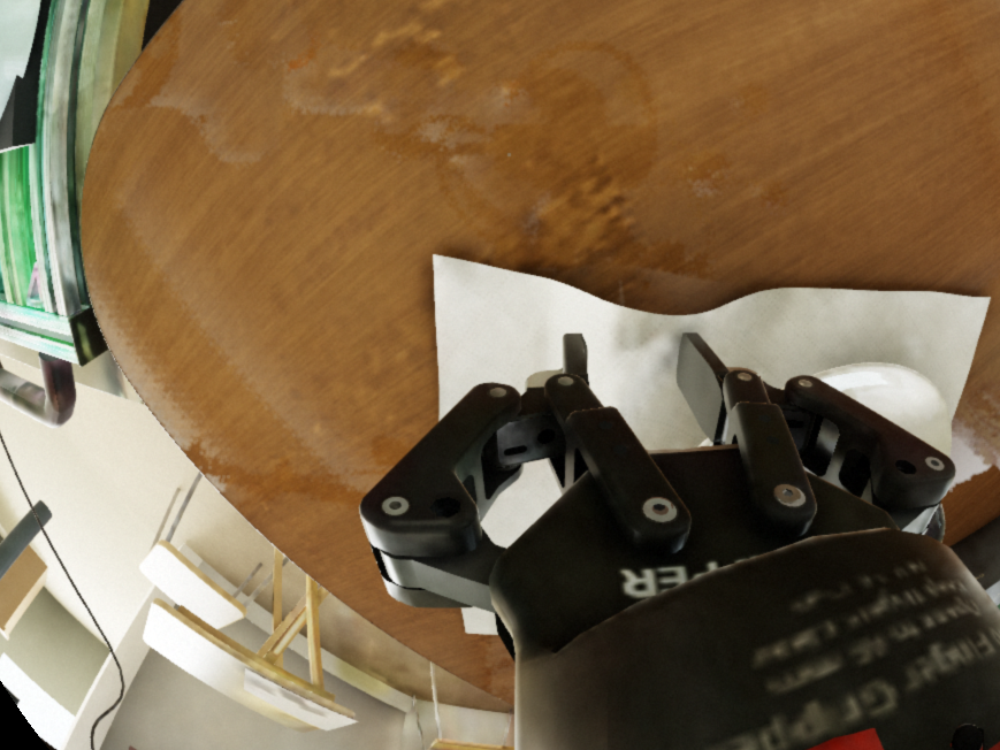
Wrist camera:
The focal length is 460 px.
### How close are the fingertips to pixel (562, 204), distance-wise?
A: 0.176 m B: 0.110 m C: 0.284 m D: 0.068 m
D

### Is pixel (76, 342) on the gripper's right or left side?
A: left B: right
A

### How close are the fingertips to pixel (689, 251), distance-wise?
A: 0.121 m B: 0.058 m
B

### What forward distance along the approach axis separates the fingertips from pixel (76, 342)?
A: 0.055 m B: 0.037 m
B

